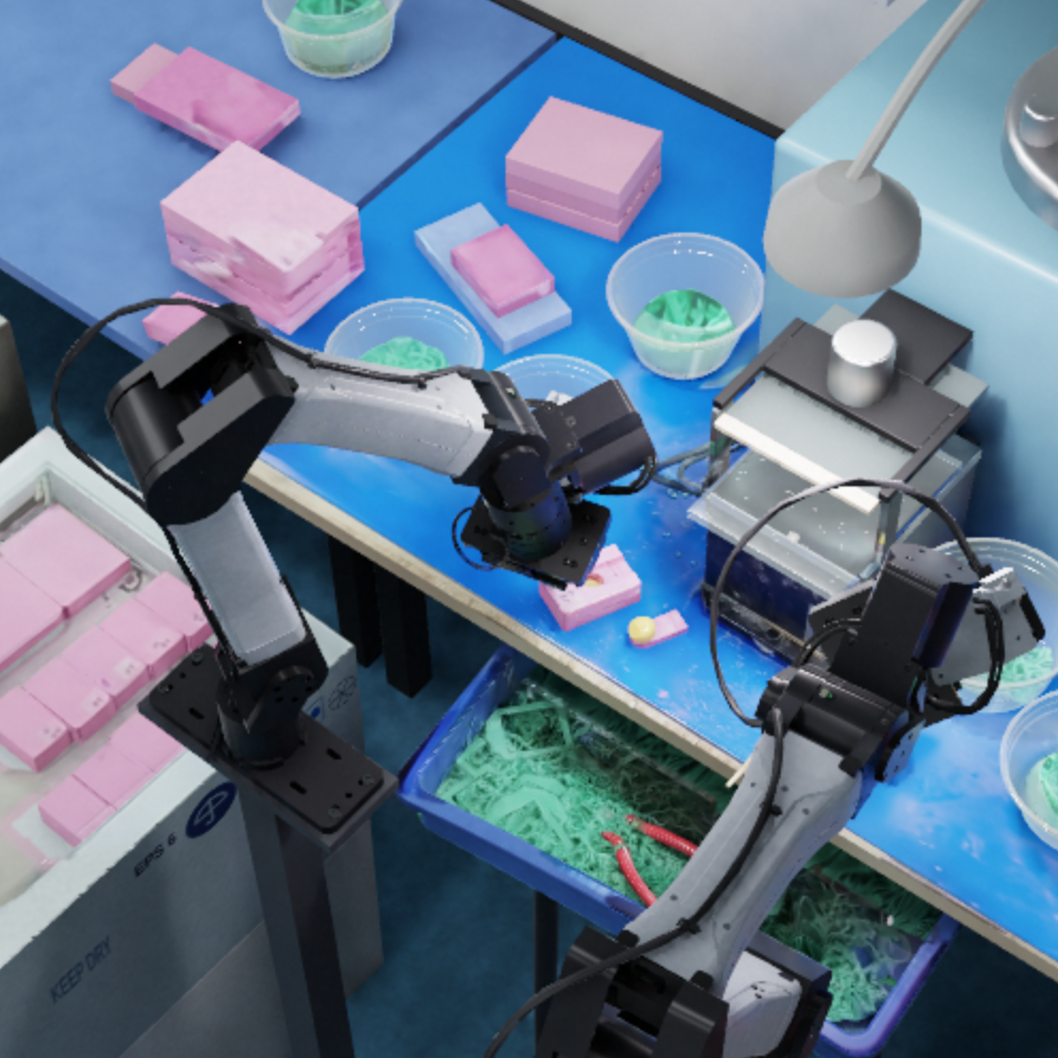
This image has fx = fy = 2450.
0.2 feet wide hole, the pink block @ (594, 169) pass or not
no
